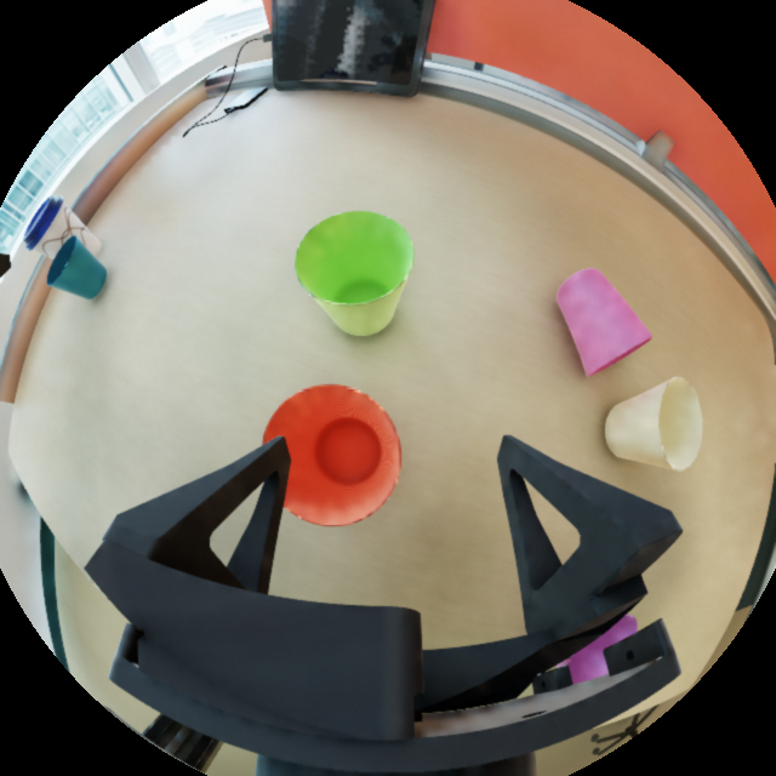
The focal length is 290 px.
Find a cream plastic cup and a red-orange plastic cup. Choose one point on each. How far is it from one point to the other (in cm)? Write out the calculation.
Cream plastic cup: at (646, 424), depth ≈ 16.7 cm
Red-orange plastic cup: at (330, 423), depth ≈ 23.0 cm
Offset across the image ≈ 24.9 cm
Depth offset = 23.0 - 16.7 = 6.3 cm
Straight-line distance = √(offset across the image² + depth offset²) = √(24.9² + 6.3²) = 25.7 cm
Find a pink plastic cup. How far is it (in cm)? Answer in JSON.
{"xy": [615, 335], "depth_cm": 18.7}
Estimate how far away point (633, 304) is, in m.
0.263
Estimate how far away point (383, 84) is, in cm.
31.6
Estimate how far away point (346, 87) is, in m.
0.333
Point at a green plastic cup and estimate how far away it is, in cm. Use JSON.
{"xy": [374, 260], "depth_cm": 22.5}
